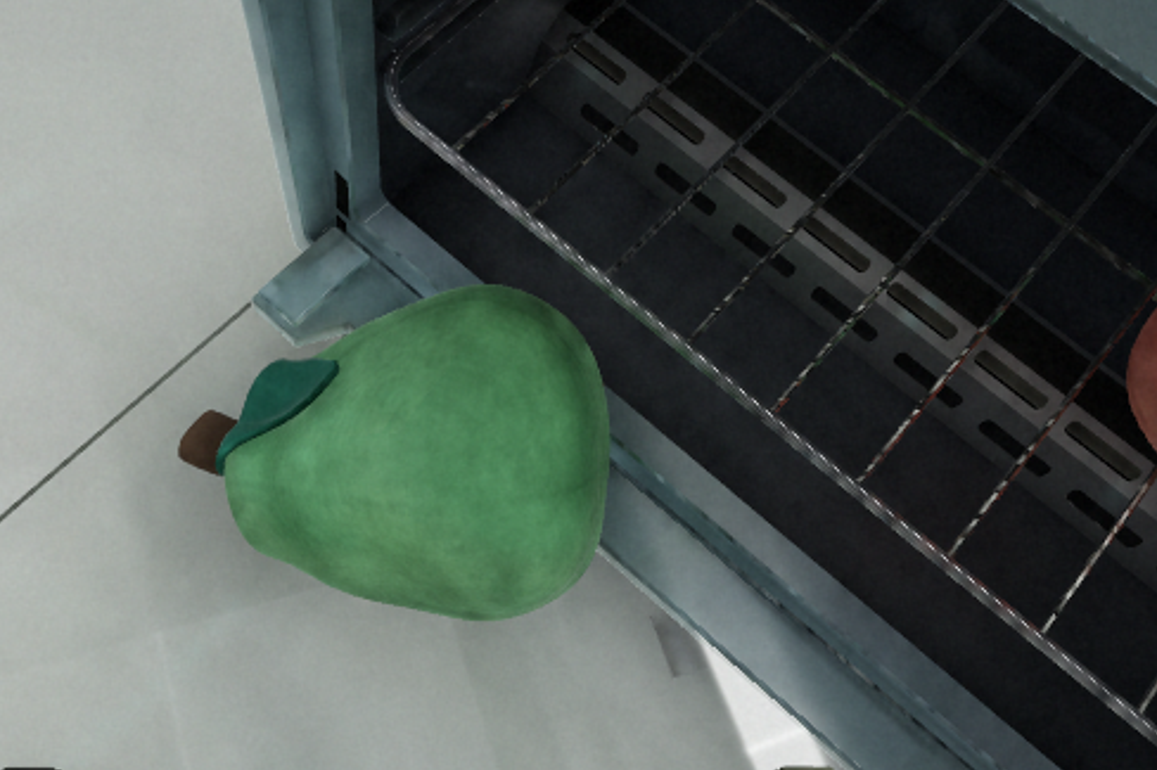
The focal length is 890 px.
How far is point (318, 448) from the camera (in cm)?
16.2
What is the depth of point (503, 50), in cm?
22.4
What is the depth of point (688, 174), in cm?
23.0
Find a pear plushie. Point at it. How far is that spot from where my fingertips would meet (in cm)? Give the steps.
Where the fingertips would meet: at (423, 720), depth: about 12.3 cm
Pear plushie: at (510, 482), depth: about 15.3 cm
Ahead = object depth - fingertip depth = 15.3 - 12.3 = 3.0 cm
Right of the fingertips: about 1.4 cm
Down from the fingertips: about -3.4 cm
Distance = sqrt(ahead^2 + right^2 + down^2) = sqrt(3.0^2 + 1.4^2 + (-3.4)^2) = 4.7 cm
